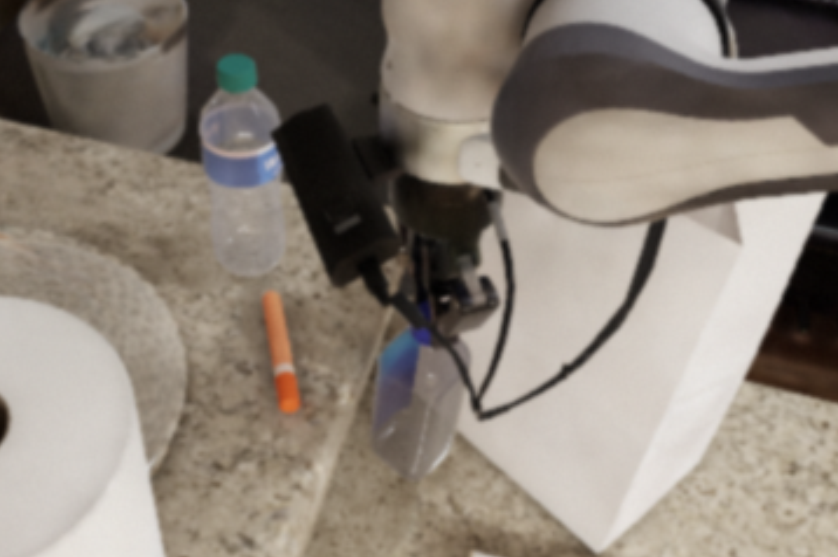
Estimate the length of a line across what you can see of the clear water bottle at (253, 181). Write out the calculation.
Physical size ≈ 5.8 cm
Edge pixels: (208, 183), (280, 180)
Apparent size = √((280 - 208)² + (183 - 180)²) = 72 px
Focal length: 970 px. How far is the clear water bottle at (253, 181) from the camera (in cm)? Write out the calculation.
Depth = focal length × physical size / apparent size = 970 × 5.8 / 72 = 78.1 cm
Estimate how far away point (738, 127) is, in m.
0.402
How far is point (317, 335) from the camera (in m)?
0.805
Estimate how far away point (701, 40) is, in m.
0.433
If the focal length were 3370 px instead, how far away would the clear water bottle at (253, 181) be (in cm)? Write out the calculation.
Depth = focal length × physical size / apparent size = 3370 × 5.8 / 72 = 271.5 cm
